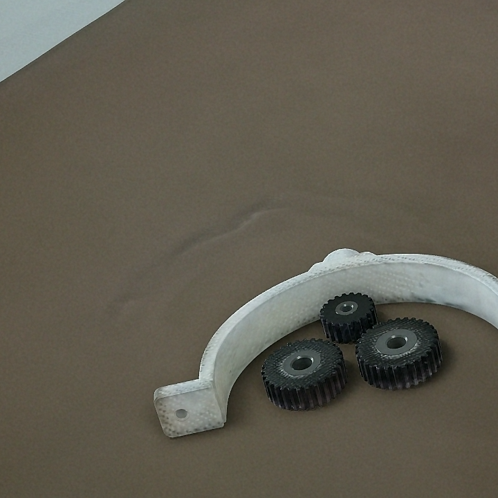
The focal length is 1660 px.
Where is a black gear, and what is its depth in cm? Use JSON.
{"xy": [292, 377], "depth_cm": 63.2}
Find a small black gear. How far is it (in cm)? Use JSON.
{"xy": [348, 315], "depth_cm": 66.1}
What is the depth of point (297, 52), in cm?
89.0
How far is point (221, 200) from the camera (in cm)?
77.5
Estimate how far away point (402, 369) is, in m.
0.626
